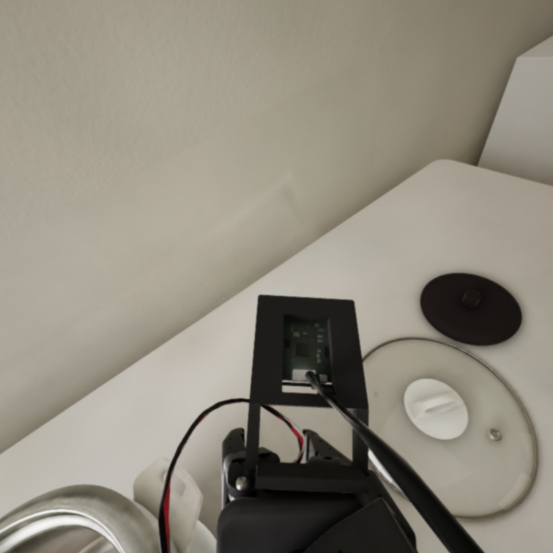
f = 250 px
* **the point at column 280, row 290 camera range:** 48.8 cm
* **viewer distance to the point at column 79, row 357:** 44.7 cm
* **dist the point at column 280, row 290 to the point at column 280, row 49:** 37.0 cm
* **the point at column 206, row 218 to the point at column 355, row 523 straight line:** 42.0 cm
